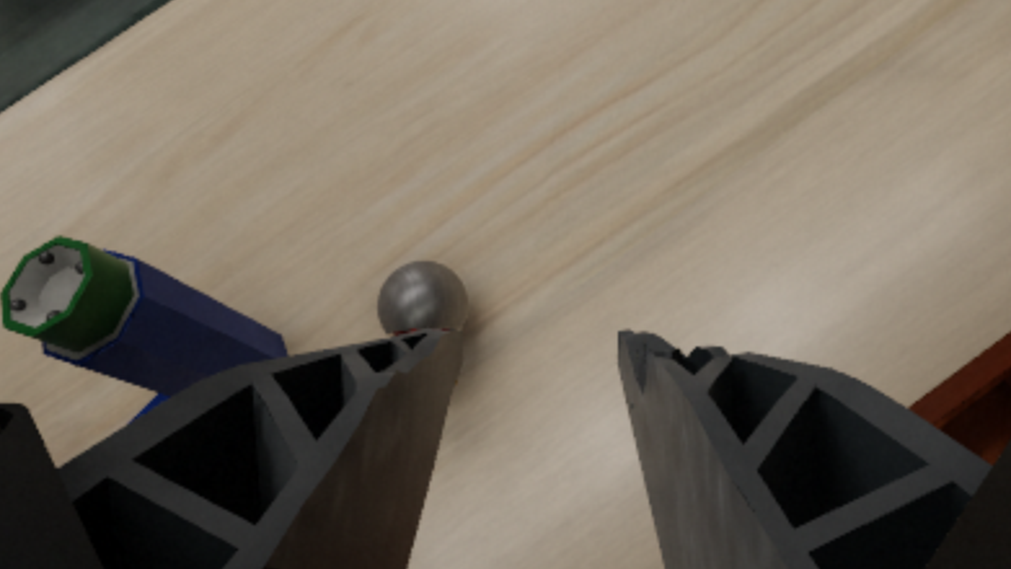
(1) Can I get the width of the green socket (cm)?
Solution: 3.4 centimeters
